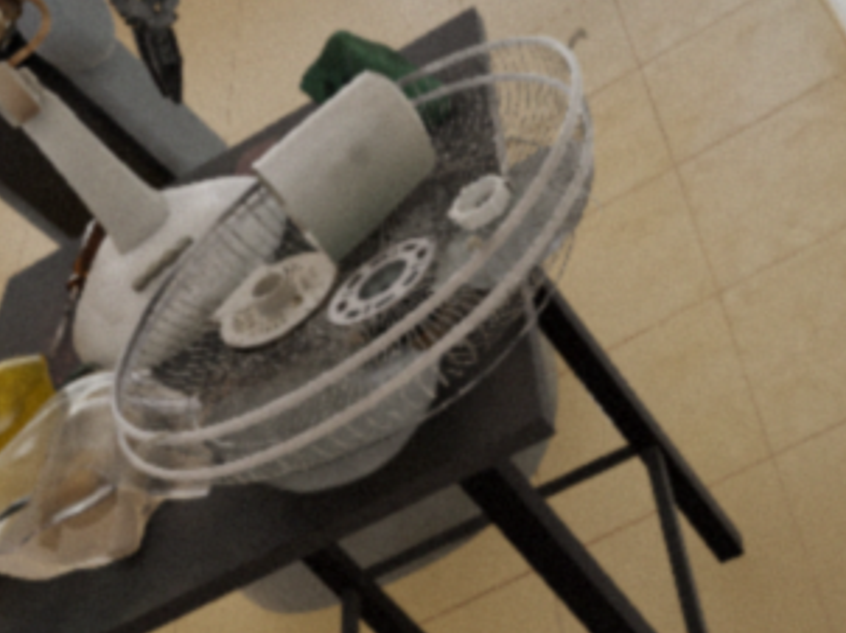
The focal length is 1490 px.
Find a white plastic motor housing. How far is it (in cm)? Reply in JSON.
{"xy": [343, 191], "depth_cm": 110.8}
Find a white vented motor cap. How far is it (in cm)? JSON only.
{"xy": [273, 284], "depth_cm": 115.8}
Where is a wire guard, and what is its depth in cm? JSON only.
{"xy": [121, 441], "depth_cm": 104.2}
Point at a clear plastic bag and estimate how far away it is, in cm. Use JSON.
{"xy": [57, 480], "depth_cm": 105.6}
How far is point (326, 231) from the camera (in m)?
1.11
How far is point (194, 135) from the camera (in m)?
1.81
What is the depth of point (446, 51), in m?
1.40
